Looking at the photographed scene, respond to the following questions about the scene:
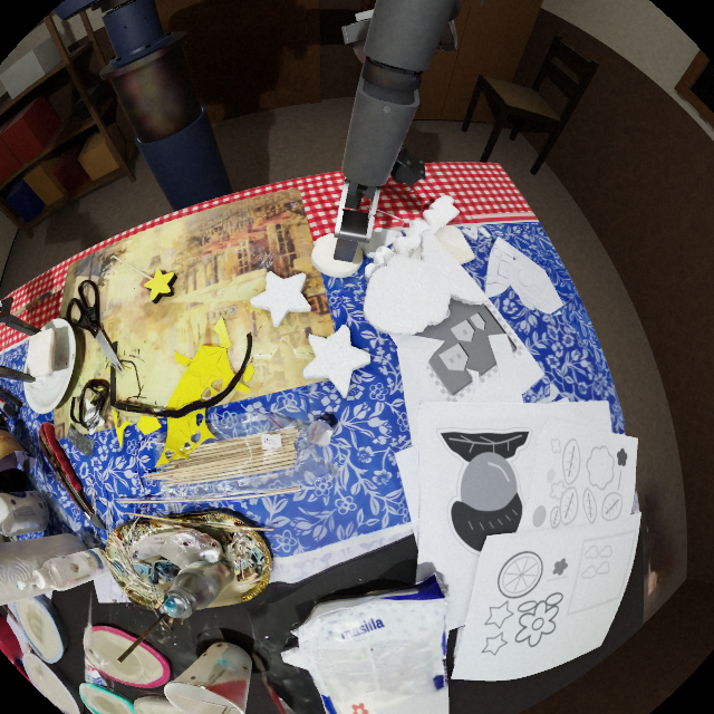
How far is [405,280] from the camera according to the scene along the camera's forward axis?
39.3 cm

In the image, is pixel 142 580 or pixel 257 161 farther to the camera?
pixel 257 161

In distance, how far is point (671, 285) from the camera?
3.406ft

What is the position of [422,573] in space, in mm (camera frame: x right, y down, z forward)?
(75, 250, 302)

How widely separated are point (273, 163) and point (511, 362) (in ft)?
5.416

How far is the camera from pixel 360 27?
0.858 feet

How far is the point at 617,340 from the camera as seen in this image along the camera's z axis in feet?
4.122

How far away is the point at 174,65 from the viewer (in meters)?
0.340

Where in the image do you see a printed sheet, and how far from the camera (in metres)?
(561,486), 0.335 metres

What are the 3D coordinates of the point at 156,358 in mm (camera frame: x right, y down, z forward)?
(-265, 2, 364)

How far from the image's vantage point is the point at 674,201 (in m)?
0.854

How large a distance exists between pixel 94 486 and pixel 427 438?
1.487 feet

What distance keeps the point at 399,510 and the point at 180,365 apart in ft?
1.051

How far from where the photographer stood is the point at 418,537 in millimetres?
318

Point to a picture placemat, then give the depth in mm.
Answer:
(214, 256), 412 mm

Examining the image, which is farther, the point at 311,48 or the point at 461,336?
the point at 311,48

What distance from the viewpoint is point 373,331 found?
1.273 ft

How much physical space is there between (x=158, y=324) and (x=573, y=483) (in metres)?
0.607

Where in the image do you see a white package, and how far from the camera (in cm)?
(370, 662), 22.5 cm

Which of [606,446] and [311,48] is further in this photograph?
[311,48]
